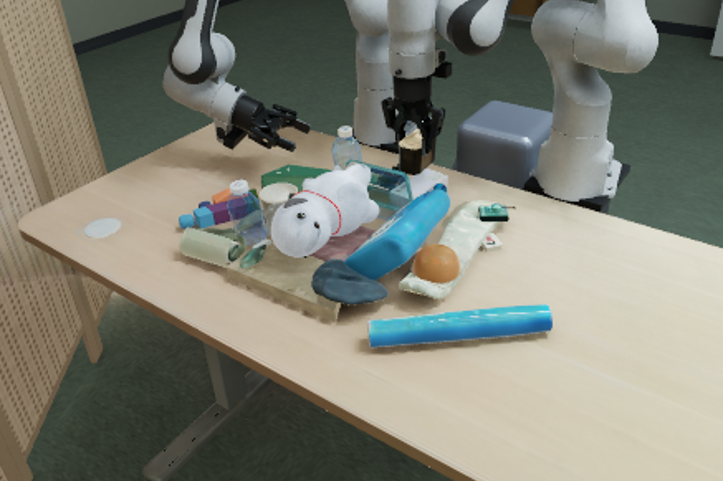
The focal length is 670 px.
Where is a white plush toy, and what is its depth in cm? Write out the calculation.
Pixel: (330, 215)
Edges: (306, 178), (338, 236)
Span in the image = √((338 - 306)² + (236 - 178)²) = 66 px
True span ≈ 12.2 cm
Depth = focal length · true span / span in the image = 670 · 12.2 / 66 = 123.8 cm
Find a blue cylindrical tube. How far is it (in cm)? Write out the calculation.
Pixel: (424, 323)
Edges: (367, 335), (552, 317)
Span in the image = √((552 - 367)² + (335 - 317)²) = 186 px
True span ≈ 29.1 cm
Depth = focal length · true span / span in the image = 670 · 29.1 / 186 = 104.8 cm
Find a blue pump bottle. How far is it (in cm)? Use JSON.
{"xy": [421, 215], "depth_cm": 118.5}
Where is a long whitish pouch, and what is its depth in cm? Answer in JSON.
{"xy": [465, 225], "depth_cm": 130.1}
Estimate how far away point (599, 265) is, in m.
1.222
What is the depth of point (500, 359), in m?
1.027
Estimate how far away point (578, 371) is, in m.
1.002
